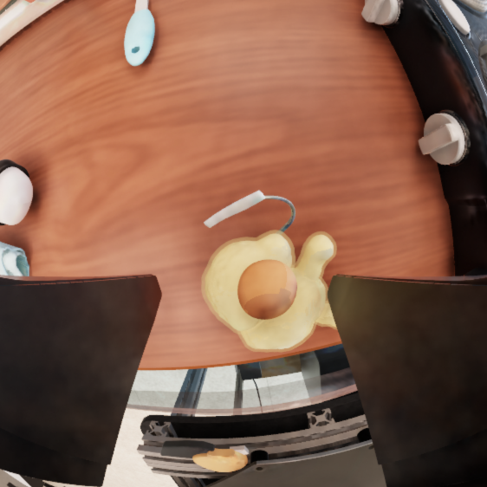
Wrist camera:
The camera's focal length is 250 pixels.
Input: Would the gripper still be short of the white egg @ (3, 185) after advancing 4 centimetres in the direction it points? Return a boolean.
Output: false
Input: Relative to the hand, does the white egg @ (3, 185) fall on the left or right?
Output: left
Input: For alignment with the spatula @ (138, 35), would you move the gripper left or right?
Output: left
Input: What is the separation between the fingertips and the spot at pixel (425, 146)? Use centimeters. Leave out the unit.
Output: 11.9
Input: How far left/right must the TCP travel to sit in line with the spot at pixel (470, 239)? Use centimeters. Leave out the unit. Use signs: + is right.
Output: 12.9
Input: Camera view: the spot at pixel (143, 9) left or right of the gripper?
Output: left
